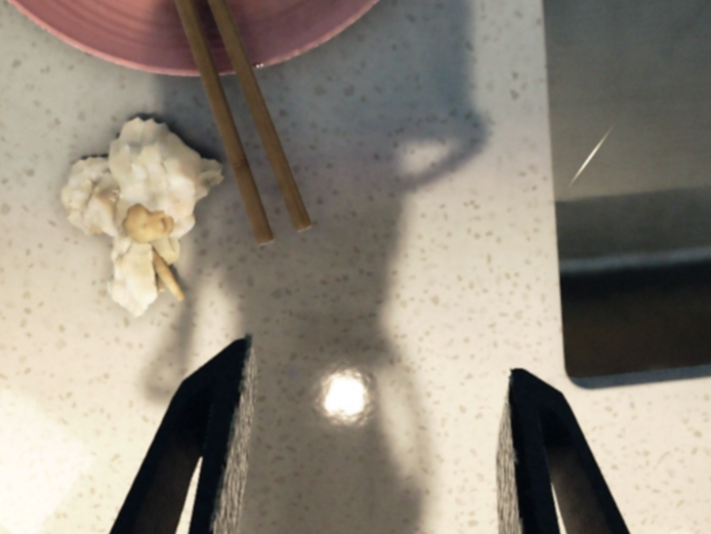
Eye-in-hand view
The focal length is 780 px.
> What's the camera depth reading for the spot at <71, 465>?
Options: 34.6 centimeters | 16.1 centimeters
34.6 centimeters
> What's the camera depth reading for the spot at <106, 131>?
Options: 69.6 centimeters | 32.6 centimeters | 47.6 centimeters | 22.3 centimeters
32.6 centimeters
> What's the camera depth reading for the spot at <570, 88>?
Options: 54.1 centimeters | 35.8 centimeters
54.1 centimeters
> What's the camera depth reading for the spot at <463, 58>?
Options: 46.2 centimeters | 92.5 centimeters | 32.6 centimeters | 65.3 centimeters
32.6 centimeters
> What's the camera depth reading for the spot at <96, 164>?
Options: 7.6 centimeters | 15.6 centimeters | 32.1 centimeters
32.1 centimeters
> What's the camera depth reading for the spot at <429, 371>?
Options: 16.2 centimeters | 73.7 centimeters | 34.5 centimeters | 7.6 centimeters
34.5 centimeters
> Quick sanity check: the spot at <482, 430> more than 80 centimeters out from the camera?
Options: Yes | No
No
